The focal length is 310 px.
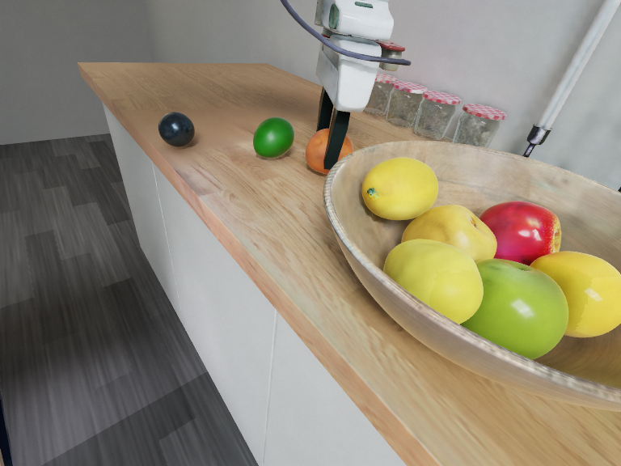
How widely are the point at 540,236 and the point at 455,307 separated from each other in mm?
153

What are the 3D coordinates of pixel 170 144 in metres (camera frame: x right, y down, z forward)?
(-0.240, -0.151, 0.532)

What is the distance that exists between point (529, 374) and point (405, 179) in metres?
0.182

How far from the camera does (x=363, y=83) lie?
1.193 ft

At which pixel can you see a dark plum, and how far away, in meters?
[179, 123], 0.511 meters

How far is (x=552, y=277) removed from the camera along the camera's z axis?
0.251 m

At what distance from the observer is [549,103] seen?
568mm

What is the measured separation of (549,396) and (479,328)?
6.2cm

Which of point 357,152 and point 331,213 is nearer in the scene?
point 331,213

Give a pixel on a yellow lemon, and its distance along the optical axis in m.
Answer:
(388, 188), 0.287 m

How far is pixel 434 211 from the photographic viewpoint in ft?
0.968

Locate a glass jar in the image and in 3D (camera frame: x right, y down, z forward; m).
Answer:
[400, 110], at (0.227, -0.309, 0.783)

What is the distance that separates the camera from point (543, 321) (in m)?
0.209

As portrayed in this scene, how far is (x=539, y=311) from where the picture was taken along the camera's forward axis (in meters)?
0.209

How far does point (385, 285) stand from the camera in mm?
183

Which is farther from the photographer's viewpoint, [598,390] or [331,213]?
[331,213]

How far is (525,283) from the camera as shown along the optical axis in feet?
0.711

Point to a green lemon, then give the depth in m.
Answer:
(273, 138), 0.516 m

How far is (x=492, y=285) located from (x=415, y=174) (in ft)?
0.390

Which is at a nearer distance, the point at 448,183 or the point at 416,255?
the point at 416,255

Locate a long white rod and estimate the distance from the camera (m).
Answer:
(555, 106), 0.561 m

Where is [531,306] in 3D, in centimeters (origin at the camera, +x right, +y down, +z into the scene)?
(14.9, 4.9, 21.0)
